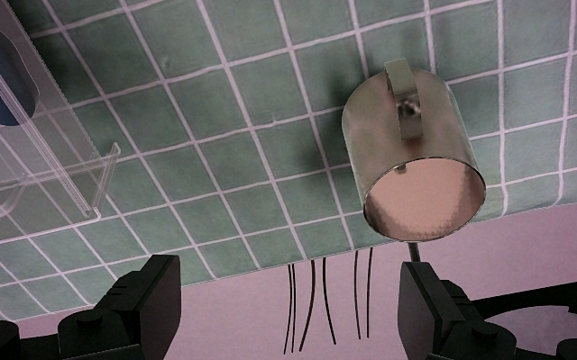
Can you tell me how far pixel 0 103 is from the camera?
0.294 m

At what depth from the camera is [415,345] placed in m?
0.132

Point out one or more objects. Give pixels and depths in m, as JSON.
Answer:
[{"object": "metal pitcher", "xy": [432, 160], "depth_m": 0.346}]

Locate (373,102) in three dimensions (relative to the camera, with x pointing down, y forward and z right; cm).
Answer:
(-4.4, 30.3, 4.8)

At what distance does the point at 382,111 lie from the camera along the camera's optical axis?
29.4cm

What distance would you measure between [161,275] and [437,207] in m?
0.219

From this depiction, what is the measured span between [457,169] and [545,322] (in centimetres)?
21.3

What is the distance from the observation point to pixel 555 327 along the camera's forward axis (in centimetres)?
44.6

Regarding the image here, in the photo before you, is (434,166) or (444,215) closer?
(444,215)

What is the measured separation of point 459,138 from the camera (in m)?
0.278

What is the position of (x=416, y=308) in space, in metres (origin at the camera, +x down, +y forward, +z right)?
(0.031, 0.132, 0.031)

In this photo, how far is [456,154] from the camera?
0.870ft

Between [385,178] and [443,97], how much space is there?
0.222 ft

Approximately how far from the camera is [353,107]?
0.317 metres

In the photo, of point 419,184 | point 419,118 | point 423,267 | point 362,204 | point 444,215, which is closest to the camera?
point 423,267

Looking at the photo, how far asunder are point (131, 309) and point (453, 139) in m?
0.204

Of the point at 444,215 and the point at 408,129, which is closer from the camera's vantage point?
the point at 408,129

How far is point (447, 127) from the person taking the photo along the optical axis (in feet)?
0.918
